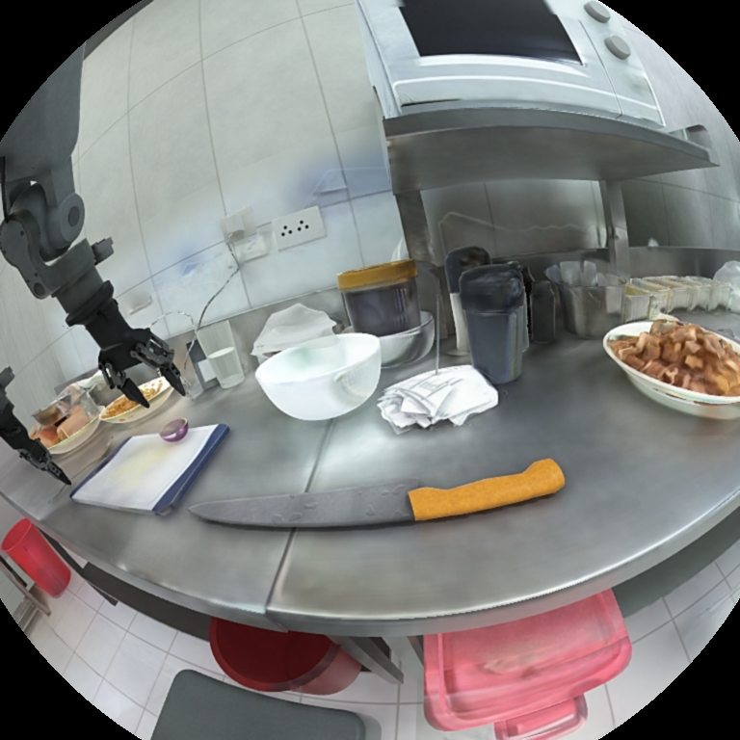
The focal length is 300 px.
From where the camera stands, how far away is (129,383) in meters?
0.339

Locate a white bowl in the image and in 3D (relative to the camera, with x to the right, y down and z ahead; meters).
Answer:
[286, 382], at (-0.098, 0.014, 0.343)

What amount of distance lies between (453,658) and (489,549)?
32.7cm

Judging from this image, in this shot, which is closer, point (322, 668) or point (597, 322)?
point (322, 668)

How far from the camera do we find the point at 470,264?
0.440 meters

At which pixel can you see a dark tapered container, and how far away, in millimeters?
[496, 322], 349 millimeters

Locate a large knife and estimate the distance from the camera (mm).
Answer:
(387,495), 238 mm

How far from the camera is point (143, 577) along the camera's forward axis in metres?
0.178

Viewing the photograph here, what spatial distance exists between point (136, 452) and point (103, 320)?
27.6cm

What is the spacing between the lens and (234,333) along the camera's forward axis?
682mm

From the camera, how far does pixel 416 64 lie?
20.4 centimetres

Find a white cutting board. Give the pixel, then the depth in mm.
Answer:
[118, 485], 313 mm

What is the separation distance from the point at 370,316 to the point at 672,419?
457mm

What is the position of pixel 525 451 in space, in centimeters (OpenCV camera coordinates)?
(14.9, 7.8, 25.4)

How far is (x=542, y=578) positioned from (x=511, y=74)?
478 millimetres

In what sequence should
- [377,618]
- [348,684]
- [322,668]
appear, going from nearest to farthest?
1. [377,618]
2. [322,668]
3. [348,684]

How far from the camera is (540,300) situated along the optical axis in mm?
450

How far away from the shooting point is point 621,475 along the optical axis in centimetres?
18.1

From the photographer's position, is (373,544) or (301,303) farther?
(301,303)

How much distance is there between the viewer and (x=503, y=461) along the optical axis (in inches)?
9.92

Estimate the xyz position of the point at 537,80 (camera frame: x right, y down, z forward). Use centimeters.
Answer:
(19.5, -33.8, 19.1)
